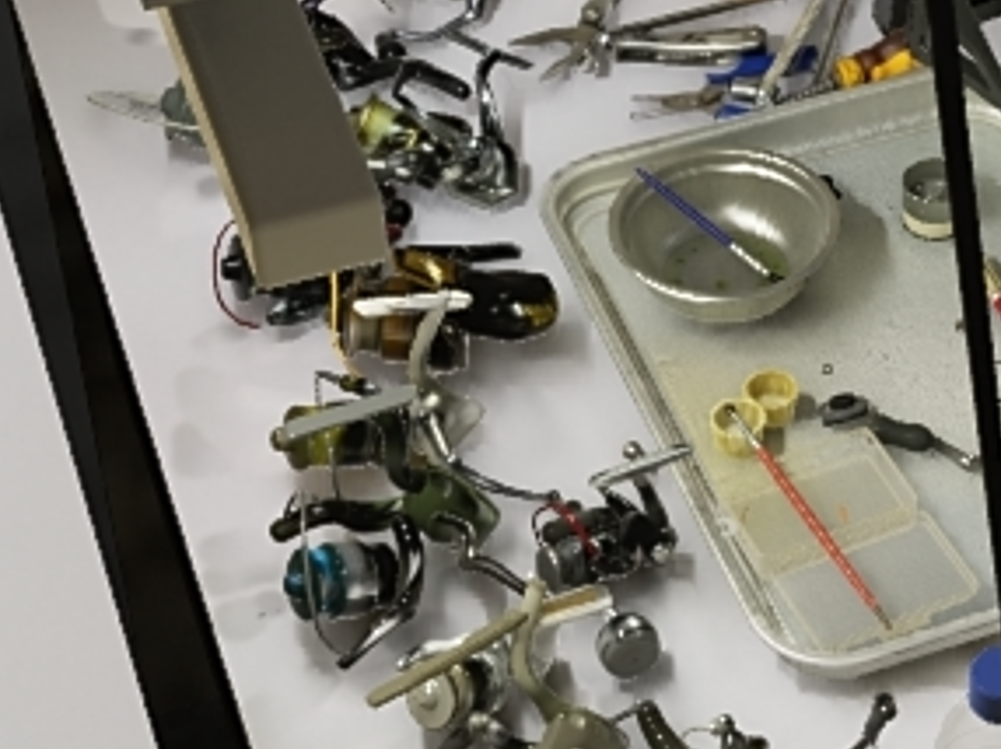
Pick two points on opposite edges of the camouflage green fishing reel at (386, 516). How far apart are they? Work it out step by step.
Real size ≈ 10.0 cm
Edges: (290, 556), (468, 483)
Size in pixels = √((468 − 290)² + (556 − 483)²) = 192 px
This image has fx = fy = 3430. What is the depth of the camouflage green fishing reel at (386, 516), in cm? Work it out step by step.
Distance from the camera = focal length × real size / size in pixels = 3430 × 10.0 / 192 = 178.6 cm
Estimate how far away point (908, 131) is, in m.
2.12
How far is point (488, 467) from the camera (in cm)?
189.5
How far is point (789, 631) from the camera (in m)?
1.80
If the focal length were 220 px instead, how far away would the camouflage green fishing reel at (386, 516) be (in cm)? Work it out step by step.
Distance from the camera = focal length × real size / size in pixels = 220 × 10.0 / 192 = 11.5 cm
